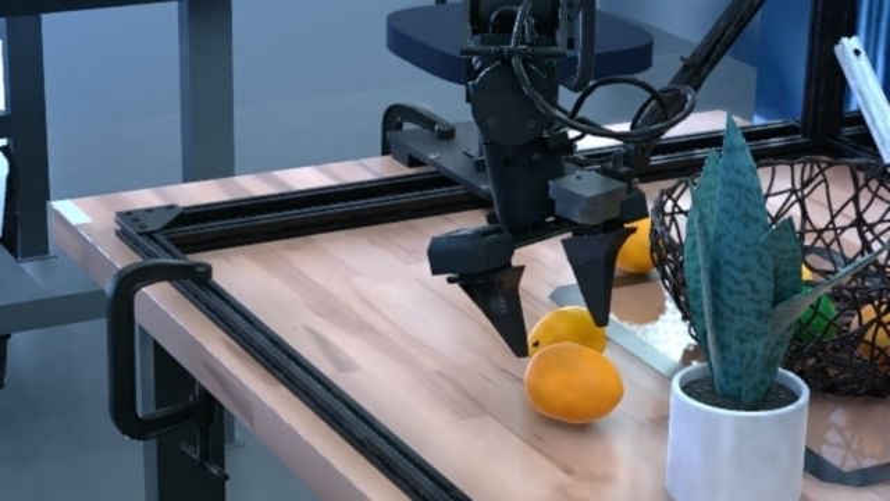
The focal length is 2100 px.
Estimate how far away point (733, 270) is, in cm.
136.7
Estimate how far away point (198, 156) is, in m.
3.25
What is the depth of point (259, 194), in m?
2.06
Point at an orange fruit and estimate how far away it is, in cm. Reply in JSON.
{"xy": [580, 382], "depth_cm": 152.9}
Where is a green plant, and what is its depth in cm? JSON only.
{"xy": [751, 324], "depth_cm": 138.4}
